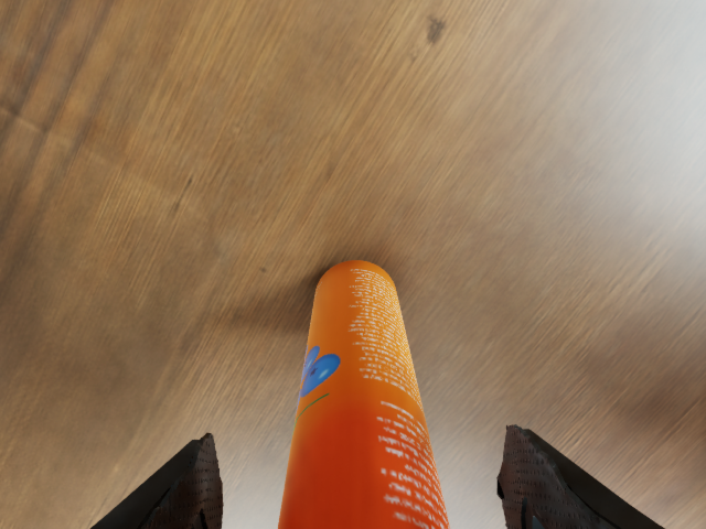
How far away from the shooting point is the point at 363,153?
0.152 meters

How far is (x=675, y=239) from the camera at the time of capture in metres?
0.163

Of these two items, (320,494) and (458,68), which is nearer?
(320,494)

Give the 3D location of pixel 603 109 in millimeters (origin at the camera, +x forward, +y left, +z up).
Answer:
(149, -75, 46)

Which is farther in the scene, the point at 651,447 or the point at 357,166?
the point at 651,447

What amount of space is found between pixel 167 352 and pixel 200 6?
11.1 centimetres

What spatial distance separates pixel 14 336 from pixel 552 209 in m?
0.186

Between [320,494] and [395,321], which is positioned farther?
[395,321]

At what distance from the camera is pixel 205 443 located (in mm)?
87

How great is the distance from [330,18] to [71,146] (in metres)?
0.086

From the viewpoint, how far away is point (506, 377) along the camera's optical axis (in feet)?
0.591

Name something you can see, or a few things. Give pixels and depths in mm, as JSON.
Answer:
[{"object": "orange tube", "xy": [357, 374], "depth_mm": 99}]

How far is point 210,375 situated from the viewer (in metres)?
0.179

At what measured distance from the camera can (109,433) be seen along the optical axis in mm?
187

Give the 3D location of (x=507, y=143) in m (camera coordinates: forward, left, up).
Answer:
(0.152, -0.047, 0.037)

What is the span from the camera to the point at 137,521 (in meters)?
0.063

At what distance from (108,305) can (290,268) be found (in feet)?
0.209

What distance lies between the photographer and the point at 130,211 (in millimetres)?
158
